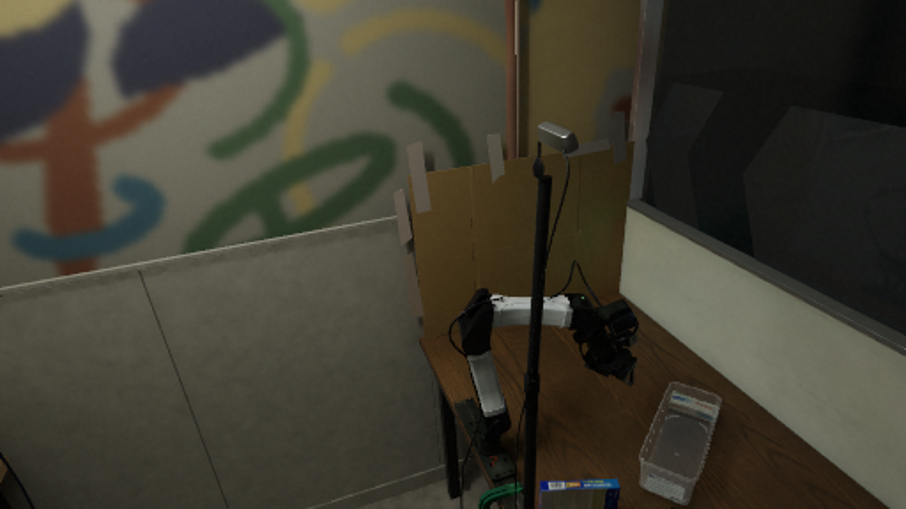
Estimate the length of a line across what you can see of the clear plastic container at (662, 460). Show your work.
Actual size: about 14.3 cm
Edges: (649, 430), (707, 453)
Size in the image = sqrt((707 - 649)^2 + (453 - 430)^2) = 62 px
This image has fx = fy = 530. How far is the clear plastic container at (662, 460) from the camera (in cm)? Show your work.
Distance from the camera = focal length * actual size / size in the image = 530 * 14.3 / 62 = 122.2 cm
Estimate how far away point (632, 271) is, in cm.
194.4
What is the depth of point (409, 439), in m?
2.06
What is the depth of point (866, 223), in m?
1.14
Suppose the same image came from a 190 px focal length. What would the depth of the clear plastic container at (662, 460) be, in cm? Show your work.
Distance from the camera = focal length * actual size / size in the image = 190 * 14.3 / 62 = 43.8 cm
